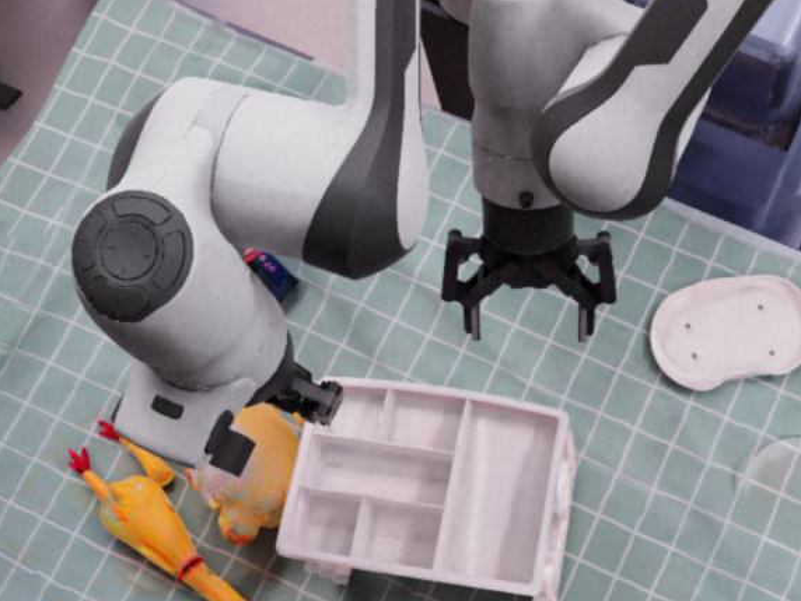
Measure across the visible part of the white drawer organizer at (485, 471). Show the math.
True size ≈ 24.5 cm
Edge pixels: (294, 469), (569, 513)
Apparent size = √((569 - 294)² + (513 - 469)²) = 278 px
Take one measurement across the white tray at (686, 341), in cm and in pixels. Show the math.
True size ≈ 10.5 cm
Edge pixels: (722, 277), (743, 378)
Apparent size = √((743 - 722)² + (378 - 277)²) = 103 px
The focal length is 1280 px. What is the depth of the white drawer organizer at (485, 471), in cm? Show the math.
Distance = focal length × true size / apparent size = 1280 × 24.5 / 278 = 112.8 cm
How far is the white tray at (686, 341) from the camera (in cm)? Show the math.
Distance = focal length × true size / apparent size = 1280 × 10.5 / 103 = 130.5 cm
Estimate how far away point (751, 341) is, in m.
1.288
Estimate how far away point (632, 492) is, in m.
1.253
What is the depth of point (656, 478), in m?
1.256
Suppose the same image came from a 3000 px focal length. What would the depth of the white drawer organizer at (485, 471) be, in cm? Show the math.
Distance = focal length × true size / apparent size = 3000 × 24.5 / 278 = 264.4 cm
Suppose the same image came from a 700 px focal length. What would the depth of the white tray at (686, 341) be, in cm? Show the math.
Distance = focal length × true size / apparent size = 700 × 10.5 / 103 = 71.4 cm
